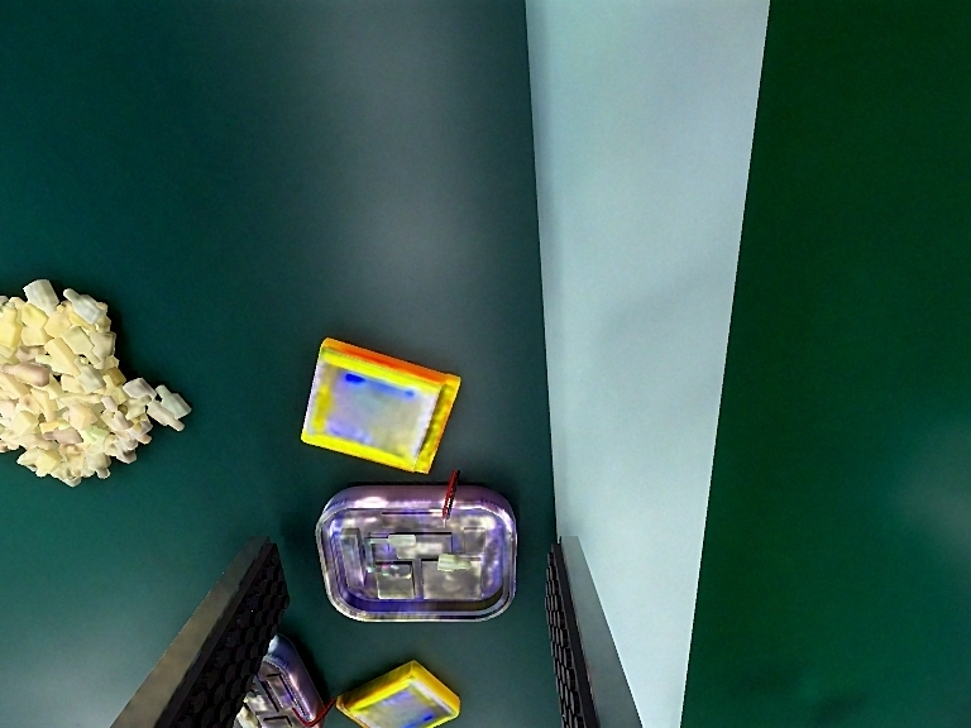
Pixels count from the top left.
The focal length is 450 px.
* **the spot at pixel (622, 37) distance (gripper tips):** 121 mm
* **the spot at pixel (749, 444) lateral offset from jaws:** right by 96 mm
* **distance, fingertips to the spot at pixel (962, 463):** 166 mm
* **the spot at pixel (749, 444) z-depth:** 134 mm
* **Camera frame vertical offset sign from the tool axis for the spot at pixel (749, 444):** up
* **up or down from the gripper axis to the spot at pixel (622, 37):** up
